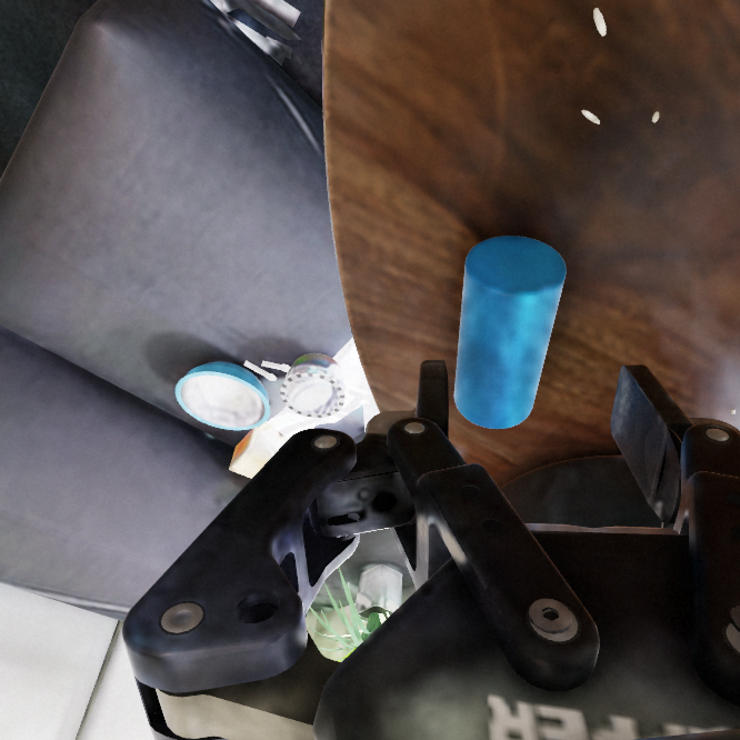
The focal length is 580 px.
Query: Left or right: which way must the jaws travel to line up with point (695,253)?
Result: Right.
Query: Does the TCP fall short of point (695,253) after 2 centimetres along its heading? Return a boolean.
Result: True
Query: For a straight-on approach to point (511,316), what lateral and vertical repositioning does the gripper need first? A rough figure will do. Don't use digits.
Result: Left: one centimetre, then up: two centimetres.
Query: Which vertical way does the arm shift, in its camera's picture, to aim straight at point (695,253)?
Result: Up.
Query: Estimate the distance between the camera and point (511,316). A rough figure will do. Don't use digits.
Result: Seventeen centimetres.
